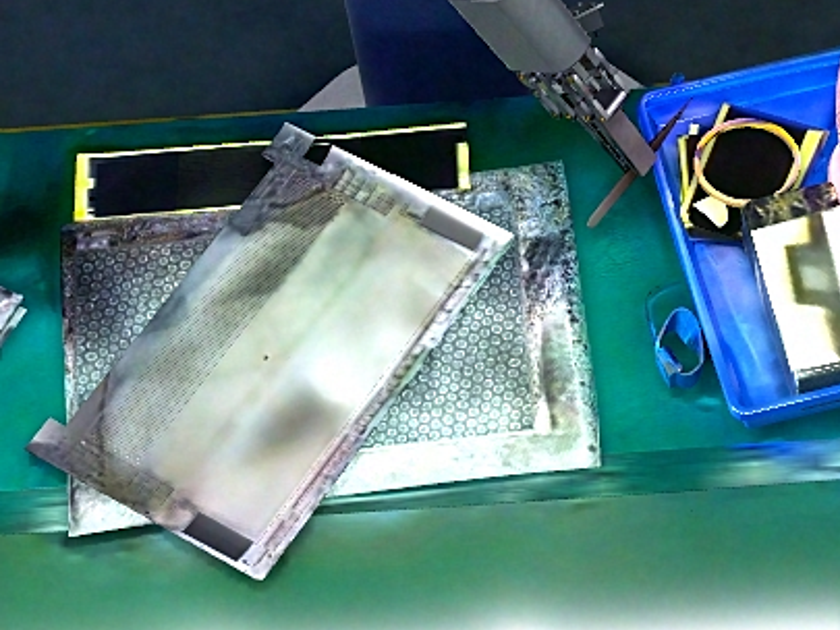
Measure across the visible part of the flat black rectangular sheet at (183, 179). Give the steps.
Real size ~ 15.8 cm
Edge pixels: (74, 188), (265, 174)
Size in the image = sqrt((265 - 74)**2 + (188 - 174)**2) = 192 px
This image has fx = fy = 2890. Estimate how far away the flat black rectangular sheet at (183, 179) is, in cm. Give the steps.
Distance = focal length * real size / size in the image = 2890 * 15.8 / 192 = 237.8 cm
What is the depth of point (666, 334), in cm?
228.1
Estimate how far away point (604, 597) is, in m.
2.165
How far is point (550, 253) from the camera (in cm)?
232.4
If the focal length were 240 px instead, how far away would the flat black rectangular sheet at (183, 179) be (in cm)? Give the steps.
Distance = focal length * real size / size in the image = 240 * 15.8 / 192 = 19.8 cm
